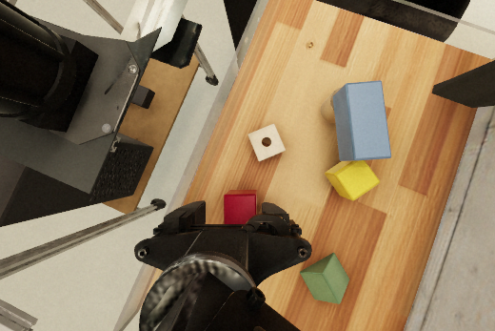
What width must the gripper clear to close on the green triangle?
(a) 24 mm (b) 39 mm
b
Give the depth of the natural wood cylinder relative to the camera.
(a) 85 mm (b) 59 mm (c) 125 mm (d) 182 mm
d
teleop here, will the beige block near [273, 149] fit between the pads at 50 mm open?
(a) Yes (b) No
a
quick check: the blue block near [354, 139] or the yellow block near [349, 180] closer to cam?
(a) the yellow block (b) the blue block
b
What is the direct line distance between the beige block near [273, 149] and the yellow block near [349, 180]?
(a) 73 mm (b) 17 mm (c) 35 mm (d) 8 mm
a
